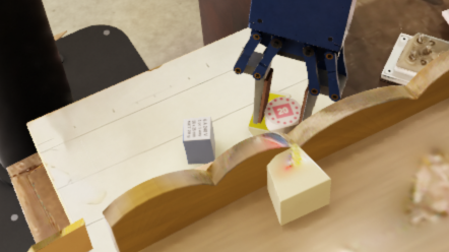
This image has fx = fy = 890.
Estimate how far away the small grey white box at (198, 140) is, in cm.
89.0
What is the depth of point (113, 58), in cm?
169.8
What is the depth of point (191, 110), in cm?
95.6
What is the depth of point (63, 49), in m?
1.726
